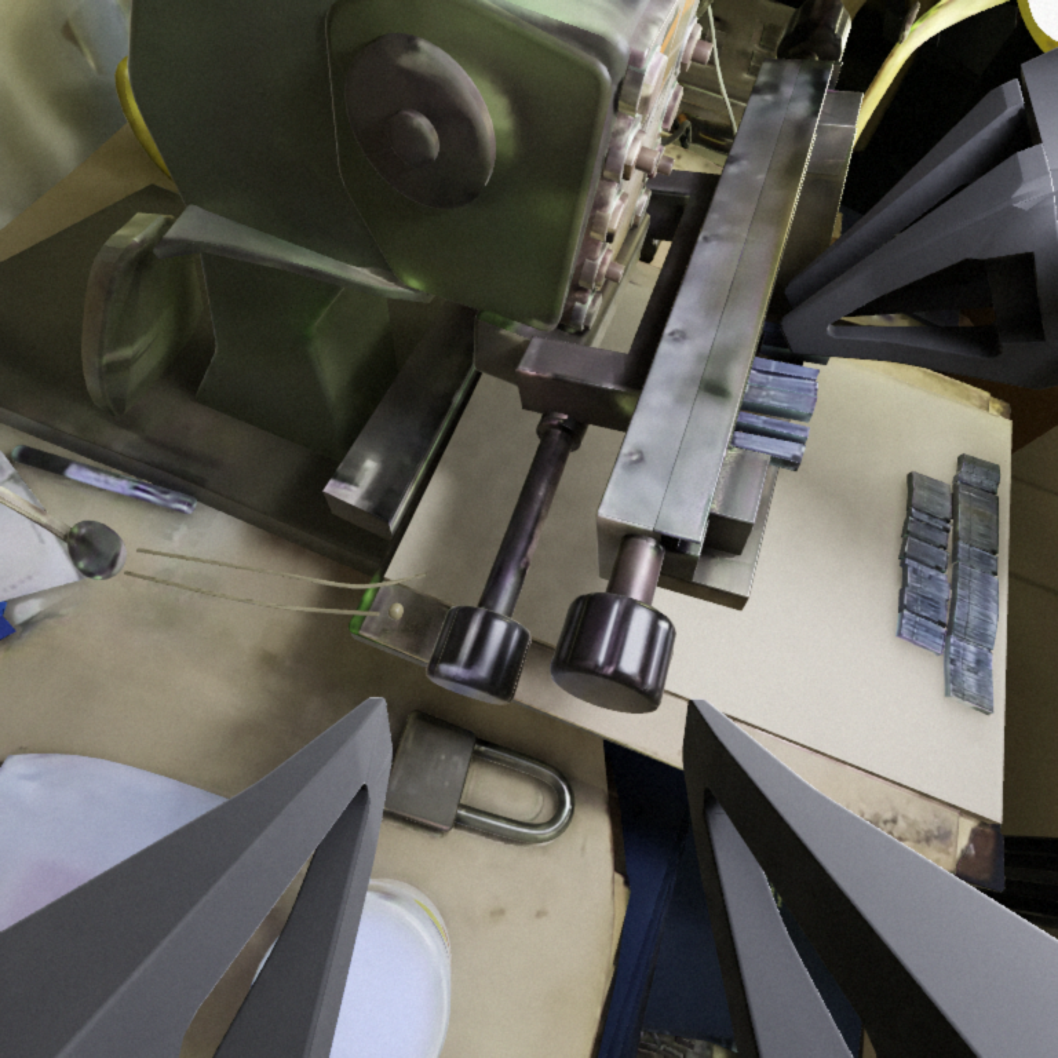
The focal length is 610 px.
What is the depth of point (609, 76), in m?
0.16
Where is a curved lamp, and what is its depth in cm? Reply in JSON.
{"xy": [901, 51], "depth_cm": 47.3}
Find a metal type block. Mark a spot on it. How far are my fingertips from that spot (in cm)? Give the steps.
Where the fingertips would meet: pixel (536, 724), depth: about 11.2 cm
Metal type block: pixel (923, 488), depth: about 36.5 cm
Forward = object depth - fingertip depth = 36.5 - 11.2 = 25.3 cm
Right of the fingertips: about 23.4 cm
Down from the fingertips: about -6.0 cm
Distance = sqrt(forward^2 + right^2 + down^2) = sqrt(25.3^2 + 23.4^2 + (-6.0)^2) = 35.0 cm
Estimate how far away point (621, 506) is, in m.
0.18
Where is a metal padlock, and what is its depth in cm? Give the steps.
Position in the image: (438, 777)
Opposite edges: (394, 757), (571, 821)
Span in the image = sqrt((571 - 394)^2 + (821 - 757)^2) = 188 px
Actual span: about 11.5 cm
Distance = focal length * actual span / span in the image = 610 * 11.5 / 188 = 37.3 cm
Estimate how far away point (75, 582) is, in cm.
41.8
